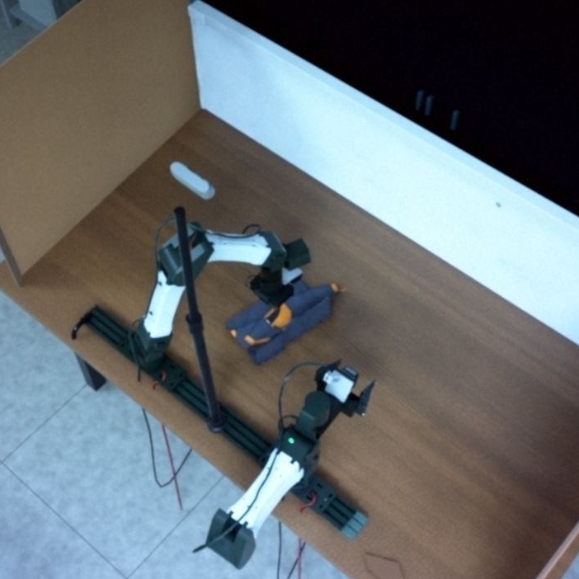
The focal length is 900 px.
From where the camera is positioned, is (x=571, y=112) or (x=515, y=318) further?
(x=515, y=318)

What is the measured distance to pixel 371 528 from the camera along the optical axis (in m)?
2.11

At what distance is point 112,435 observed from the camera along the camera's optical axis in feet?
10.02

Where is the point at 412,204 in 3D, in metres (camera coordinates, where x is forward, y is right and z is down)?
(2.480, 0.339, -0.235)

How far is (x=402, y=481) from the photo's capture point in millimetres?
2179

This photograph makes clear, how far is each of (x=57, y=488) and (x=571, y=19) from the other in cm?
210.8

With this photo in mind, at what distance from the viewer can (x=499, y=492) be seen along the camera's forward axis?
2161 millimetres

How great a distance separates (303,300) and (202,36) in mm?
842

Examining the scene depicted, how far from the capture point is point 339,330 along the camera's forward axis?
7.945 ft

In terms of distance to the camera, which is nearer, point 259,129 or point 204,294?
point 204,294

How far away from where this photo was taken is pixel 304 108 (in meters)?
2.53

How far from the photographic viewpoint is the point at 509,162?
226.5 centimetres

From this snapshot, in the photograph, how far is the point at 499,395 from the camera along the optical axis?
2.31m

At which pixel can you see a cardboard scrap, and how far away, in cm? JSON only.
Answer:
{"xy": [379, 565], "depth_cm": 205.9}

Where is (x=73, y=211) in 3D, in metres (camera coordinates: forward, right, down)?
(2.588, -0.619, -0.224)

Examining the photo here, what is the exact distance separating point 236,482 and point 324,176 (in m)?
0.98

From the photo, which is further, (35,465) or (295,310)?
(35,465)

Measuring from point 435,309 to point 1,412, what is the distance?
62.18 inches

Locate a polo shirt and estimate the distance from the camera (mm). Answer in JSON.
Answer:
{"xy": [259, 330], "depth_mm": 2387}
